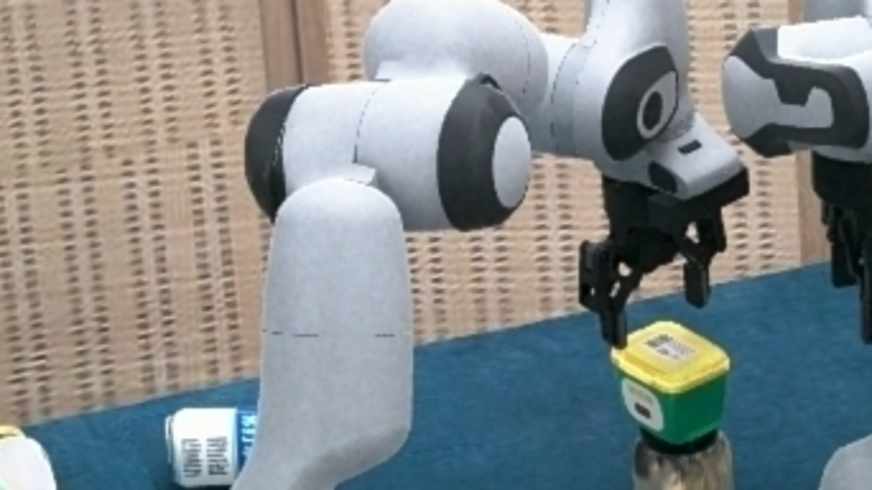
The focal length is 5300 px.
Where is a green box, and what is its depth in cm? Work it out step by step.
Position in the image: (671, 389)
Opposite edges: (670, 321), (670, 443)
Span in the image = 443 - 321 = 122 px
True span ≈ 10.9 cm
Depth = focal length × true span / span in the image = 5300 × 10.9 / 122 = 473.5 cm
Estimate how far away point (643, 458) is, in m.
4.511
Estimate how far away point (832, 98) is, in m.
3.866
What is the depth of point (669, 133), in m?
4.353
